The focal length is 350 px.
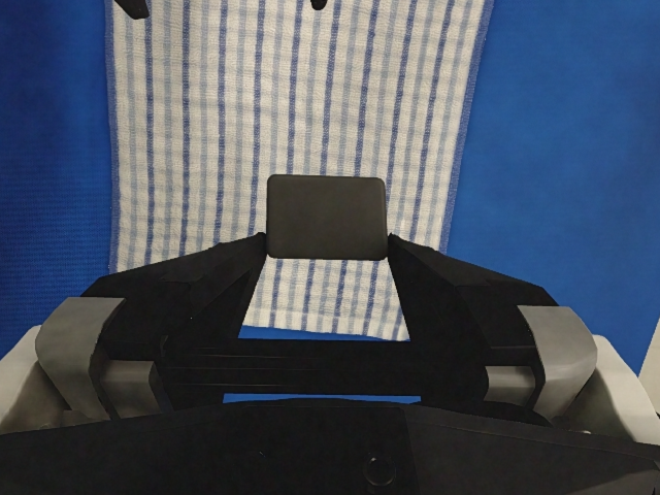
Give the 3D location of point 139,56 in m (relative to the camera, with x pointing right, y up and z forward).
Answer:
(-0.141, 0.142, 0.263)

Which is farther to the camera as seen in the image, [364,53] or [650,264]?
[650,264]

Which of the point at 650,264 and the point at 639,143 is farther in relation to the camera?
the point at 650,264

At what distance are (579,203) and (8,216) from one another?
1.539 feet

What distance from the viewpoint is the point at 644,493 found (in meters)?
0.061

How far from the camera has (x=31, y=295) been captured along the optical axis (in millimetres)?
303

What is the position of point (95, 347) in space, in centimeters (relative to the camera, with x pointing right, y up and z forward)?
(-5.1, -2.2, 7.7)

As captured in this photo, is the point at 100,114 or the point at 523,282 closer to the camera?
the point at 523,282

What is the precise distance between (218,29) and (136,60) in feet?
0.214

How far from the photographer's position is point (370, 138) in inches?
10.81

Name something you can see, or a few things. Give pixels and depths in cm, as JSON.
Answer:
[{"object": "black rectangular box", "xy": [330, 222], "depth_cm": 15.6}]

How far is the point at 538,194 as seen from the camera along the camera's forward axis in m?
0.285

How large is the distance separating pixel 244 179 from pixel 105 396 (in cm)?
21.8

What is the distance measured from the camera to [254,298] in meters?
0.301

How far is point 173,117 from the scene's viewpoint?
0.890 ft

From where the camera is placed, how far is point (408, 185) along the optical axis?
0.282m

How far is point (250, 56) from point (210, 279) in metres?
0.220

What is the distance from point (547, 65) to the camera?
26.5cm
